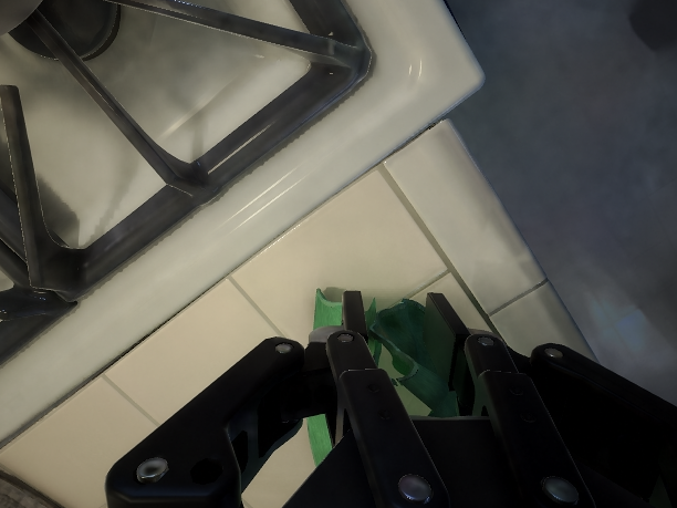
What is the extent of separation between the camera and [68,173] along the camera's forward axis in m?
0.269

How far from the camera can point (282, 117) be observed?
0.221m

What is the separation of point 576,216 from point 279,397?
1.299 metres

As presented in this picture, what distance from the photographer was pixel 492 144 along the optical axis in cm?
112.5

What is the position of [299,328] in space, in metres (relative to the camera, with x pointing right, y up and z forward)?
(-0.025, -0.048, 0.266)

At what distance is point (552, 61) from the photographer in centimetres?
106.3

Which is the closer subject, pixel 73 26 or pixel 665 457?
pixel 665 457

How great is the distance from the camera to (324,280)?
0.841 ft

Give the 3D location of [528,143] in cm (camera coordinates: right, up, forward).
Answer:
(52.2, 30.4, 112.6)

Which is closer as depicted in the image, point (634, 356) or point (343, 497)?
point (343, 497)

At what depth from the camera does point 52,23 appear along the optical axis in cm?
22.3

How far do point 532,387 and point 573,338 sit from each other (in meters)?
0.204

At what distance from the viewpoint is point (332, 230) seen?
0.809 feet

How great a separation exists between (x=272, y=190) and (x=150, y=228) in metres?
0.074

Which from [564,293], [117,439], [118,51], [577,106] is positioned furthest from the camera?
[564,293]

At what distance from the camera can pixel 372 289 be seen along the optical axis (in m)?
0.259

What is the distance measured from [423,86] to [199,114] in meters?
0.136
